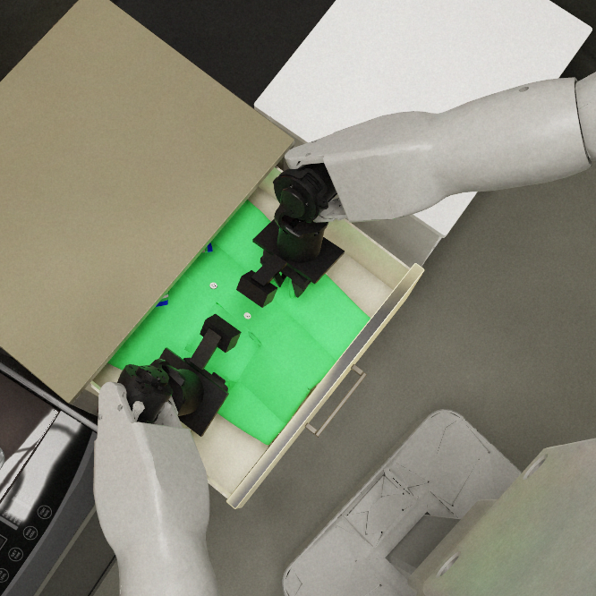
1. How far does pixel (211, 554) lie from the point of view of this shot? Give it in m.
1.95 metres
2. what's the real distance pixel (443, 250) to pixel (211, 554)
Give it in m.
0.88 metres
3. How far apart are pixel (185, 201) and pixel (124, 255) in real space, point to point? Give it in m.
0.10 metres
